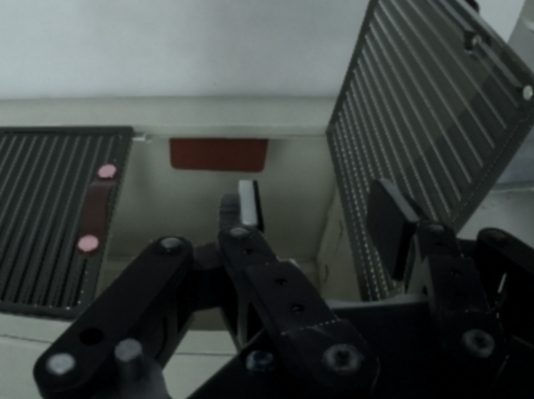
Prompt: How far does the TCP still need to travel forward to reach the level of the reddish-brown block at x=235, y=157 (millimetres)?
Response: 273 mm

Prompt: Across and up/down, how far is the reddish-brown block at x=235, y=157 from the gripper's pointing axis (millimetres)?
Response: 19 mm to the left and 78 mm down

